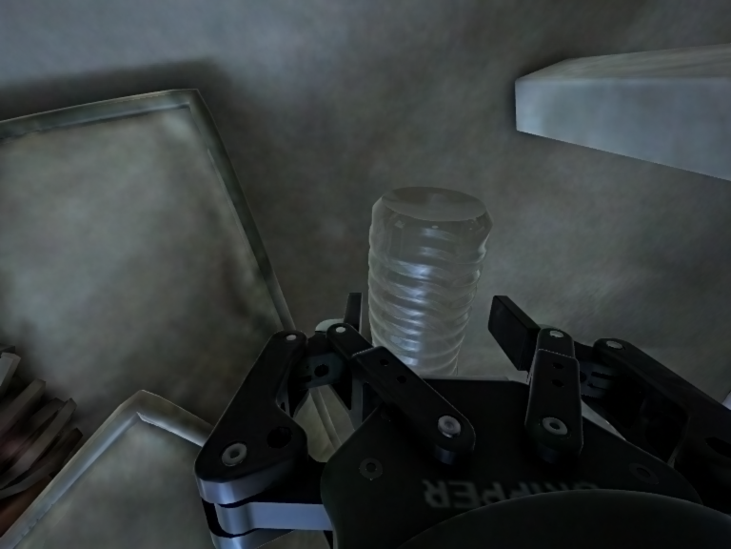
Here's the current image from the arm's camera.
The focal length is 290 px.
the spot at pixel x=330, y=145 relative to the jaws, all three axes please
[centimeters] Number only. Use signs: + is left and up and forward.
[+5.1, +8.5, +0.5]

Compute the lateral displacement of the spot at pixel x=530, y=143 from the center of the fingertips. [centimeters] Number only. Use signs: + is left.
-6.9

Shift the hand to face the spot at pixel x=651, y=169: how much over and up or down? [centimeters] Number only. Use signs: + is left and up.
[-15.5, +7.3]

wrist cam says up or down from the tool axis for the spot at pixel x=530, y=143?
up

How far does the hand have to reach forward to get level with the spot at pixel x=651, y=169? [centimeters] Number only.
5.2

